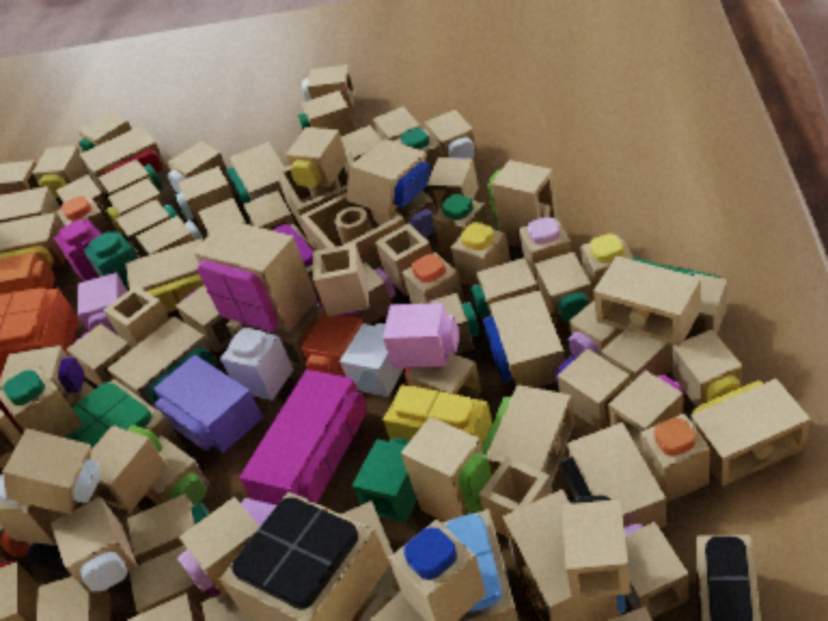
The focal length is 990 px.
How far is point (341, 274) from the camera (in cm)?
17.5
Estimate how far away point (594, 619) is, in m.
0.138
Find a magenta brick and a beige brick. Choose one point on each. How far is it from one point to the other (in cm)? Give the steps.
Magenta brick: at (300, 445), depth ≈ 16.5 cm
Beige brick: at (261, 294), depth ≈ 17.5 cm
Gap in the image plane ≈ 2.7 cm
Depth gap = 17.5 - 16.5 = 1.0 cm
Straight-line distance = sqrt(gap in the image plane^2 + depth gap^2) = sqrt(2.7^2 + 1.0^2) = 2.9 cm
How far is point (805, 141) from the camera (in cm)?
24.3
